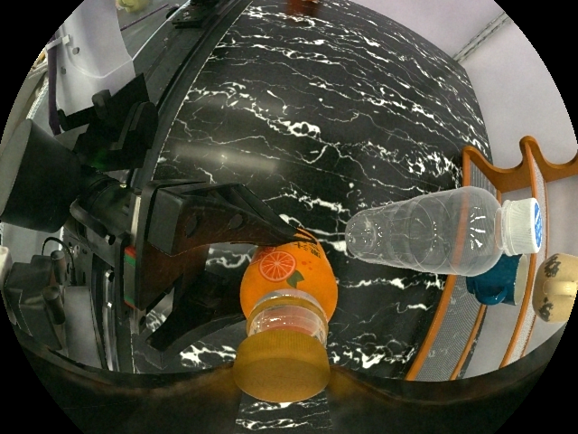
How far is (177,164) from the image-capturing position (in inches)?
8.99

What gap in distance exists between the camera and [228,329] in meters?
0.22

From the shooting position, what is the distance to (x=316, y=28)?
29.5cm

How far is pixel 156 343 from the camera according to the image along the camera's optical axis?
7.8 centimetres

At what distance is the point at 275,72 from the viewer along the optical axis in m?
0.26

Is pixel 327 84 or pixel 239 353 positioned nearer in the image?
pixel 239 353

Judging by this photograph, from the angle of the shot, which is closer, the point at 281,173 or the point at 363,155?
the point at 281,173

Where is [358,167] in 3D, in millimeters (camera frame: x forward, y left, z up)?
(266, -95, 68)

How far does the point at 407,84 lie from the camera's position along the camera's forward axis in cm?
31.2

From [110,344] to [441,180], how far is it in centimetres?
61.2

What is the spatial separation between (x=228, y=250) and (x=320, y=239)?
109 millimetres

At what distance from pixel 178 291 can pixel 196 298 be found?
1.5cm

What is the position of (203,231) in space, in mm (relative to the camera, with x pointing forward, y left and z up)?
(80, 35, -6)

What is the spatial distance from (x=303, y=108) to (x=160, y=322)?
1.141 ft

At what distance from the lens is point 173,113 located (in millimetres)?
246

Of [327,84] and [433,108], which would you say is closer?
[327,84]

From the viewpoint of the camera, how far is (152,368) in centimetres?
18.9
